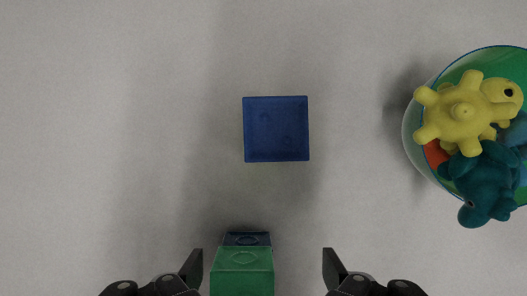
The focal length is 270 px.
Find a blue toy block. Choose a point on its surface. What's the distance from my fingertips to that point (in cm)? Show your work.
Where the fingertips would meet: pixel (263, 256), depth ~ 18.5 cm
Blue toy block: pixel (288, 125), depth ~ 21.8 cm
Forward = object depth - fingertip depth = 21.8 - 18.5 = 3.3 cm
Right of the fingertips ~ 2.1 cm
Down from the fingertips ~ -9.3 cm
Straight-line distance = sqrt(forward**2 + right**2 + down**2) = sqrt(3.3**2 + 2.1**2 + (-9.3)**2) = 10.1 cm
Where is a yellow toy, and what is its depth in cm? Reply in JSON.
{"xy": [459, 111], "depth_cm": 20.2}
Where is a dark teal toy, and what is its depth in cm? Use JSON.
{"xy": [487, 182], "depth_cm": 22.0}
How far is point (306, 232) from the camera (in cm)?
32.9
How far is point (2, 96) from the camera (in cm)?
31.5
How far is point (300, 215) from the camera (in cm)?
32.8
